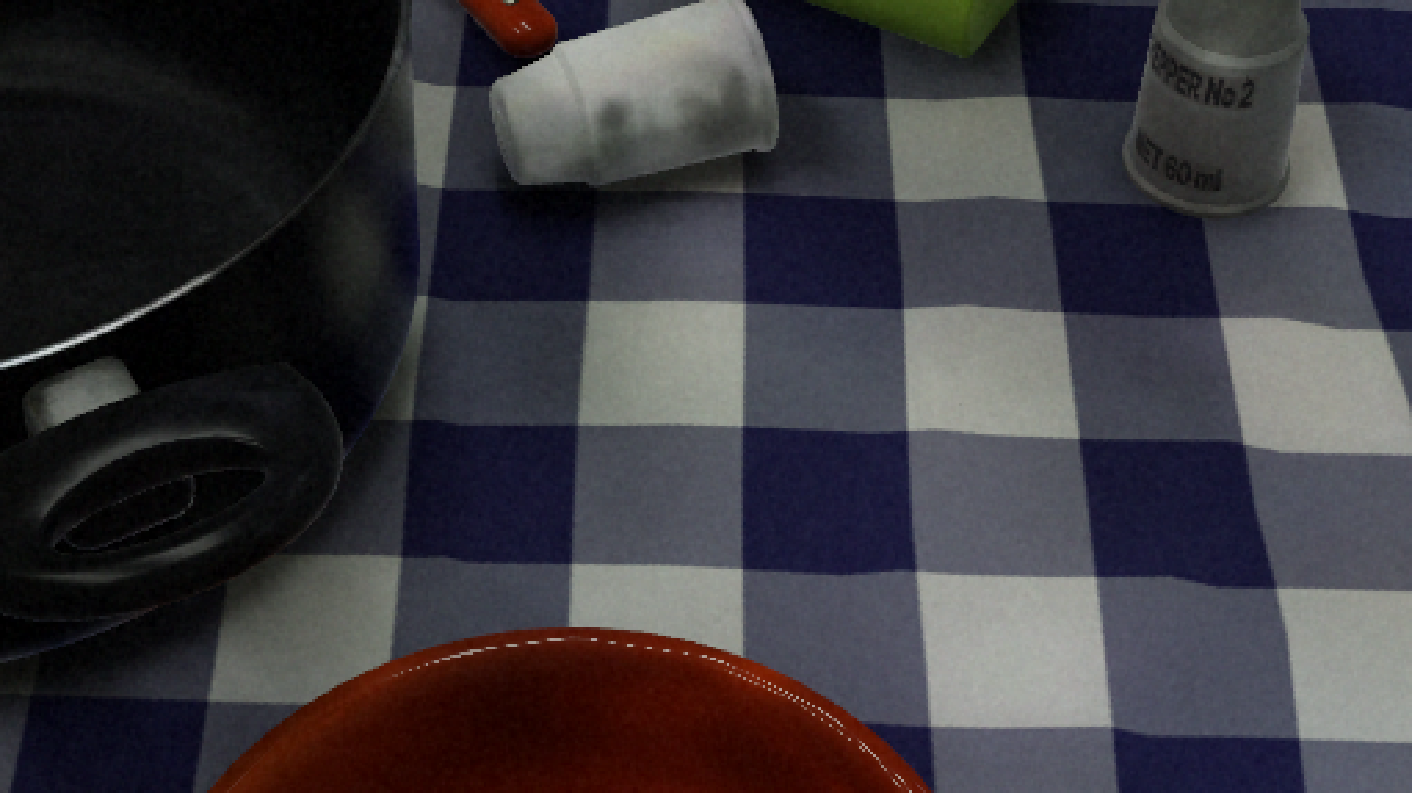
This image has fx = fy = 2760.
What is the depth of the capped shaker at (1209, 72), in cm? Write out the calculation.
Actual size ≈ 4.1 cm
Endpoints: (1144, 63), (1301, 85)
Size in pixels = √((1301 − 1144)² + (85 − 63)²) = 159 px
Depth = focal length × actual size ÷ size in pixels = 2760 × 4.1 ÷ 159 = 71.2 cm
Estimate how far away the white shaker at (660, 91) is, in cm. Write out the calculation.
Actual size ≈ 7.4 cm
Endpoints: (497, 132), (770, 64)
Size in pixels = √((770 − 497)² + (132 − 64)²) = 281 px
Depth = focal length × actual size ÷ size in pixels = 2760 × 7.4 ÷ 281 = 72.7 cm
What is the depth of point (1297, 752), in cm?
61.4
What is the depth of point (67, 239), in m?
0.731
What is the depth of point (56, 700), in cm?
62.3
